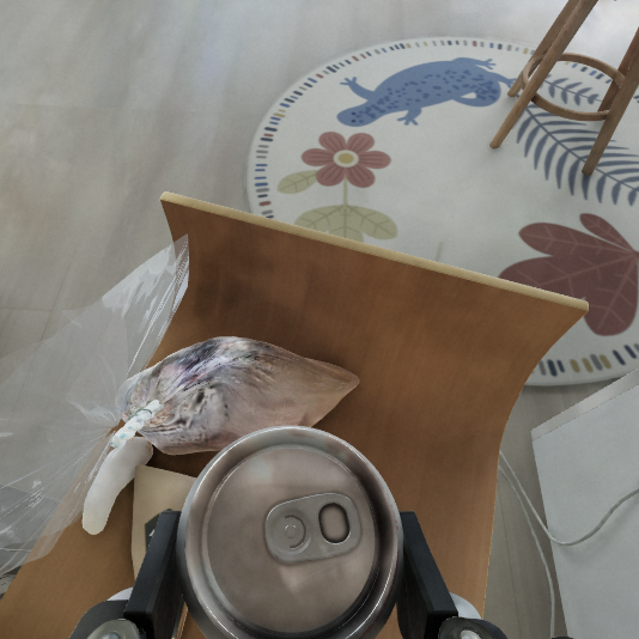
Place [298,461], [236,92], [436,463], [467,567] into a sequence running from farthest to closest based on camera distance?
[236,92]
[436,463]
[467,567]
[298,461]

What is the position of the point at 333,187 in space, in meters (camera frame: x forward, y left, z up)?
(1.377, -0.037, 0.412)

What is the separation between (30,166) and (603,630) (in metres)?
1.843

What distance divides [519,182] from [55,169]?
4.863 ft

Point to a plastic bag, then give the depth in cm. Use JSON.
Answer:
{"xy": [59, 420], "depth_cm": 17.8}

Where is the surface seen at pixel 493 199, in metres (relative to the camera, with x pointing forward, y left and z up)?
(1.389, -0.524, 0.366)

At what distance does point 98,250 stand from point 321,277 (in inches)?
41.48

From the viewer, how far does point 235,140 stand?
1.474 meters

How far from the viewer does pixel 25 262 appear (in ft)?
3.848

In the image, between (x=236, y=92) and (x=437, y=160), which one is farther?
(x=236, y=92)

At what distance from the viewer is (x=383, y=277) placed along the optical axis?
14.38 inches

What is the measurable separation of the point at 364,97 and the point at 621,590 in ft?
5.099

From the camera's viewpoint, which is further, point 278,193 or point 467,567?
point 278,193

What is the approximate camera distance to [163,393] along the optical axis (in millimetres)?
271

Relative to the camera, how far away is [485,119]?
1583 mm

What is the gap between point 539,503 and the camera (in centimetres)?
95.2

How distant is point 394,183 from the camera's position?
1400mm

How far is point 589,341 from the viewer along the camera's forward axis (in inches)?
45.41
